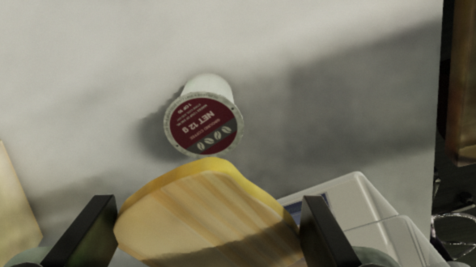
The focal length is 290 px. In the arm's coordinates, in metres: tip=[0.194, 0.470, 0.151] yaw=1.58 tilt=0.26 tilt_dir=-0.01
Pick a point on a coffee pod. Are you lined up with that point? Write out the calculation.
Coffee pod: at (217, 119)
Going straight down, the gripper lands at: (215, 117)
Gap right in the image ≈ 0.001 m
Gap up in the image ≈ -0.001 m
Image right, in the arm's axes = (cos(yaw), sin(yaw)) = (cos(1.58), sin(1.58)) = (-0.009, 1.000)
Image up, in the arm's axes = (-sin(yaw), cos(yaw)) = (-1.000, -0.009)
Move = gap right * image right + gap up * image up = 0.001 * (-0.009, 1.000) + (-0.001) * (-1.000, -0.009) = (0.001, 0.001) m
New position = tip + move = (0.194, 0.470) + (0.001, 0.001) = (0.195, 0.471) m
Distance to move = sqrt(0.001^2 + 0.001^2) = 0.001 m
Lined up (within 0.02 m)? 0.001 < 0.02, so yes
